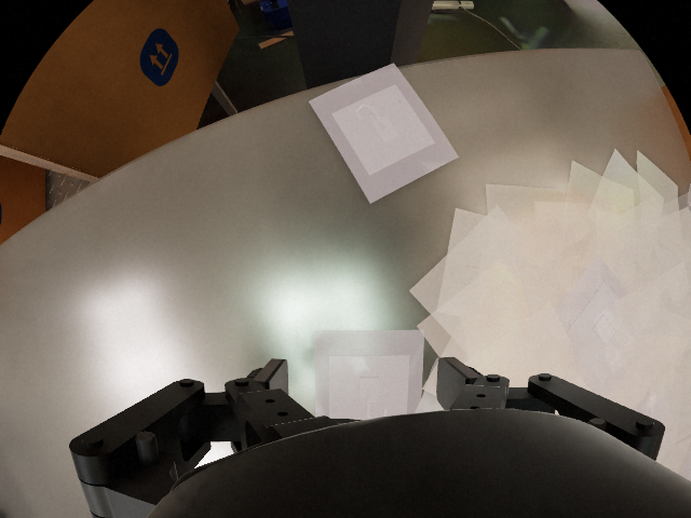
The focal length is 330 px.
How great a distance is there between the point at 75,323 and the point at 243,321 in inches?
4.90

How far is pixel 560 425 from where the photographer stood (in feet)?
0.07

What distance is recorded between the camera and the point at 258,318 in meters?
0.16

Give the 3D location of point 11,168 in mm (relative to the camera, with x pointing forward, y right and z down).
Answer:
(389, -631, -170)

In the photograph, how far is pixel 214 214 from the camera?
167 mm

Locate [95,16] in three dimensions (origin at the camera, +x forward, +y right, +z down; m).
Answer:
(0.201, -0.246, -0.239)

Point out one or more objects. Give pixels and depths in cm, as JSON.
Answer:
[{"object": "translucent bag", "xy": [592, 329], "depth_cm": 13.5}, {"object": "small translucent packet", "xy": [414, 145], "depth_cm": 16.1}]

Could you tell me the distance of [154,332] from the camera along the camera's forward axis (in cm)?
16.5

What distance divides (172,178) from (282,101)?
2.97 inches

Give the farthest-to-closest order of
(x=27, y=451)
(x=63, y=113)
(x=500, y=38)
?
(x=500, y=38) → (x=63, y=113) → (x=27, y=451)

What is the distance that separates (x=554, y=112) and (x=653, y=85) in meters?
0.14

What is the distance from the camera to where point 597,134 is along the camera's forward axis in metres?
0.17

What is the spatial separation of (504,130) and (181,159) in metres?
0.18

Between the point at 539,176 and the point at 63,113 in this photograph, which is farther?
the point at 63,113

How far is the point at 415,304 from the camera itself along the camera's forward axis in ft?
0.54

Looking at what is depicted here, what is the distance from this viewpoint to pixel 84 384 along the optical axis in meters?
0.16

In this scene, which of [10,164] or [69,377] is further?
[10,164]

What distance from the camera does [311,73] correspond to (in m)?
0.47
